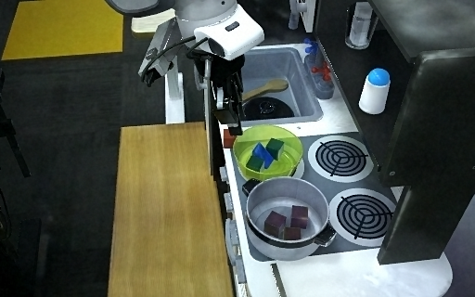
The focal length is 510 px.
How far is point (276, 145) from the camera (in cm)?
89.2
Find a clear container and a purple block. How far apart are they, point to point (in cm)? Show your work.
Clear container: at (356, 27), depth ≈ 75.8 cm
Purple block: at (272, 221), depth ≈ 77.6 cm
Offset in the image plane ≈ 31.9 cm
Depth offset = 77.6 - 75.8 = 1.8 cm
Straight-line distance = √(offset in the image plane² + depth offset²) = √(31.9² + 1.8²) = 32.0 cm
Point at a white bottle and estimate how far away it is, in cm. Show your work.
Location: (373, 106)
Opposite edges: (369, 113), (380, 68)
Apparent size = √((380 - 369)² + (113 - 68)²) = 46 px
True size ≈ 6.2 cm
Depth = focal length · true size / apparent size = 510 · 6.2 / 46 = 68.7 cm
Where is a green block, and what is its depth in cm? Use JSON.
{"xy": [272, 146], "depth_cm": 89.0}
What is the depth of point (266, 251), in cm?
74.6
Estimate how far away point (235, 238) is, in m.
0.853
